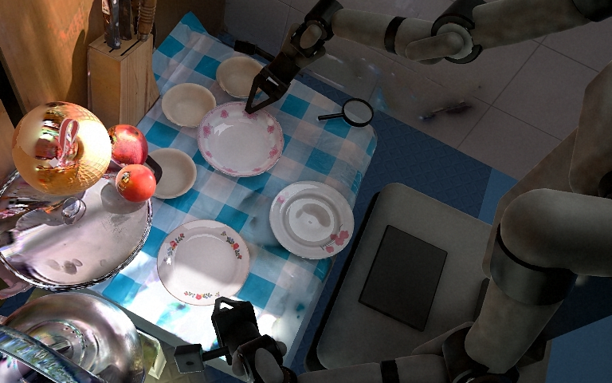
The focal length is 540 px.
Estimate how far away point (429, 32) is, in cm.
89.4
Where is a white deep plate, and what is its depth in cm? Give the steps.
Pixel: (256, 149)
Endpoints: (197, 139), (283, 139)
Size in pixels = 283 − 197 = 86 px
Real size ≈ 17.7 cm
Distance = focal length × real size / size in pixels = 540 × 17.7 / 86 = 111.1 cm
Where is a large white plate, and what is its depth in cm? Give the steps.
Pixel: (308, 229)
Endpoints: (269, 220), (353, 220)
Size in pixels = 353 − 269 = 84 px
Real size ≈ 17.5 cm
Distance = focal length × real size / size in pixels = 540 × 17.5 / 84 = 112.5 cm
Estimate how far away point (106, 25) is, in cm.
94.2
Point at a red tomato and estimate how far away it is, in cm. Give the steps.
Pixel: (143, 187)
Endpoints: (115, 183), (155, 183)
Size in pixels = 155 − 115 = 40 px
Real size ≈ 6.8 cm
Distance = focal length × real size / size in pixels = 540 × 6.8 / 40 = 91.8 cm
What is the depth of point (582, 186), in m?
0.614
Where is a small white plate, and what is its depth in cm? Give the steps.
Pixel: (211, 259)
Endpoints: (157, 262), (249, 262)
Size in pixels = 249 − 157 = 92 px
Real size ≈ 17.1 cm
Distance = focal length × real size / size in pixels = 540 × 17.1 / 92 = 100.4 cm
